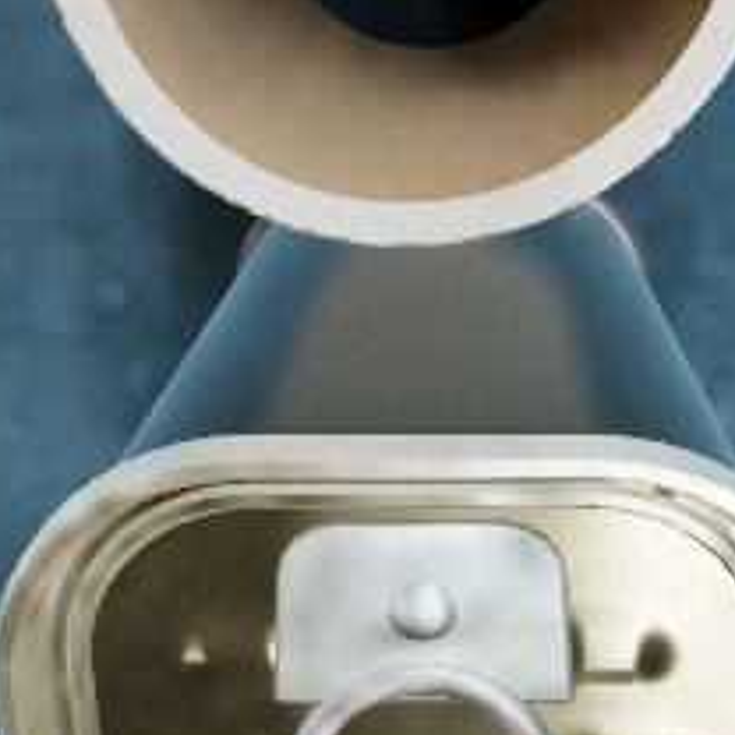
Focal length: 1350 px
how far apart pixel x=439, y=231 and the cardboard tube @ x=673, y=5
Answer in centimeters. Number only.
2.5
Quick one: pixel x=358, y=287 or pixel x=439, y=231, which is farther out from the camera?
pixel x=358, y=287
Tell me the distance from the camera to the cardboard tube @ x=673, y=5. Answer in centimeters. Number only.
9.8
Which of the two, pixel x=521, y=687 or pixel x=125, y=333, is further from the camera?
pixel x=125, y=333
